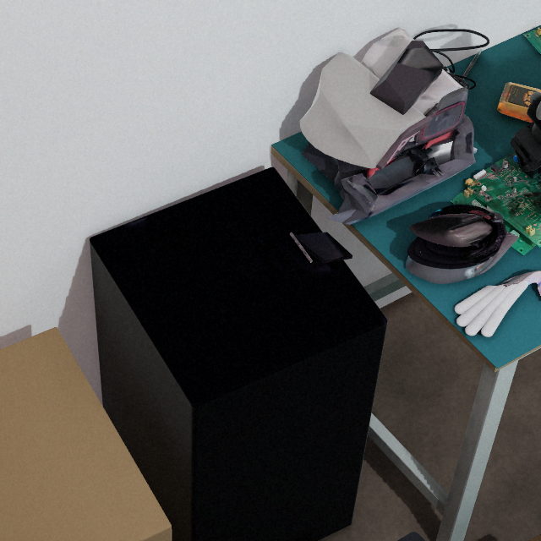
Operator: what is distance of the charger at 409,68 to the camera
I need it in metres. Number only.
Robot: 2.58
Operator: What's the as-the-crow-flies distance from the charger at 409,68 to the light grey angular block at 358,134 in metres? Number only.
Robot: 0.15
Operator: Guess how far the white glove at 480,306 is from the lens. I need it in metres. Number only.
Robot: 2.51
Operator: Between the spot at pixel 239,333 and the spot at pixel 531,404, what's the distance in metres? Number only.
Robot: 1.03
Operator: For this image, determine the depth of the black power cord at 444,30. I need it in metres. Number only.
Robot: 2.74
